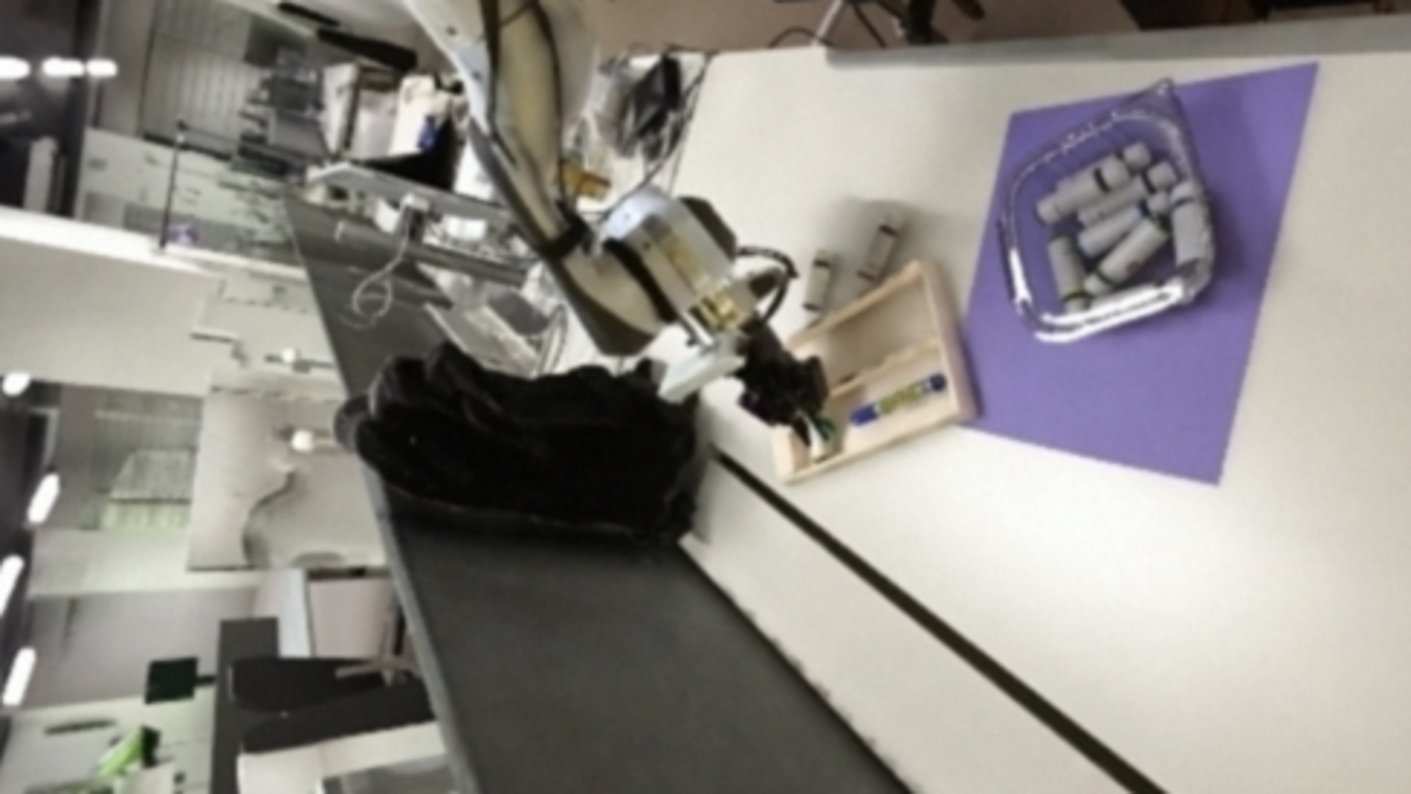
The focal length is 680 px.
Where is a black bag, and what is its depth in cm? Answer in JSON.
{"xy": [554, 456], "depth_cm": 92.3}
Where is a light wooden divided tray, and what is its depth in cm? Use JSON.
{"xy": [870, 334], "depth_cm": 82.1}
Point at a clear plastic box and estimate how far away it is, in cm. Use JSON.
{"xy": [1154, 224], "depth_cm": 52.2}
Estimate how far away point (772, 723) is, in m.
0.74
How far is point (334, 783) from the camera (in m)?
0.89
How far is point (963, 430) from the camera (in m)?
0.71
